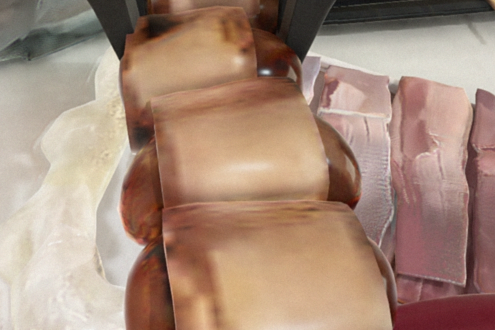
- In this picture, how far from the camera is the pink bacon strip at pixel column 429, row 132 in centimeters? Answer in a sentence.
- The pink bacon strip at pixel column 429, row 132 sits about 31.6 centimetres away.
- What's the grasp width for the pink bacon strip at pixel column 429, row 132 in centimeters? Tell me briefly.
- 3.9 centimetres or so.
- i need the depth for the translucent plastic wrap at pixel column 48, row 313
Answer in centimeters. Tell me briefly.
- Looks like 23.9 centimetres.
